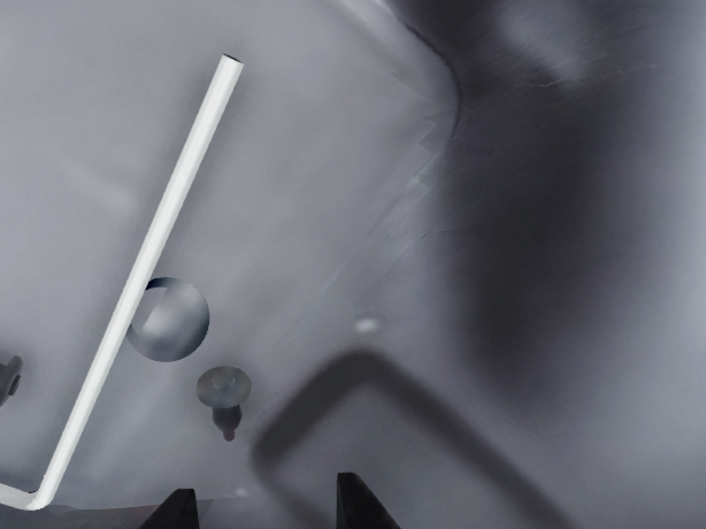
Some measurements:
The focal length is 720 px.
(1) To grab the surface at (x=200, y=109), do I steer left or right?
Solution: left
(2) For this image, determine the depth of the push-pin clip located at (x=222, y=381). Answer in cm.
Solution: 14.4 cm
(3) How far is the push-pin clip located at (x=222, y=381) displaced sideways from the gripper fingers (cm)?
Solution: left 1.0 cm
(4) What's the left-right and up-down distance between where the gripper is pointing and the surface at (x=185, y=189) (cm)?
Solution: left 1.5 cm; up 4.2 cm
